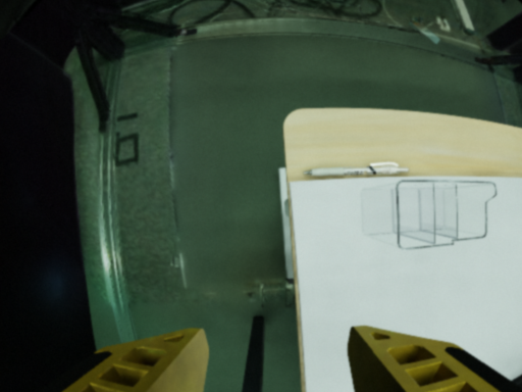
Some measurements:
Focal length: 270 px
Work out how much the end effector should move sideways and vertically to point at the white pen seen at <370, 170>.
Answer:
Right: 11.8 cm, then up: 1.4 cm
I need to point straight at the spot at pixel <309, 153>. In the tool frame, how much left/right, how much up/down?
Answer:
Right: 4.0 cm, then up: 3.2 cm
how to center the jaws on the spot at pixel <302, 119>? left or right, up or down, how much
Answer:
Right: 3.2 cm, then up: 7.5 cm
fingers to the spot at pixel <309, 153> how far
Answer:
About 27.4 cm
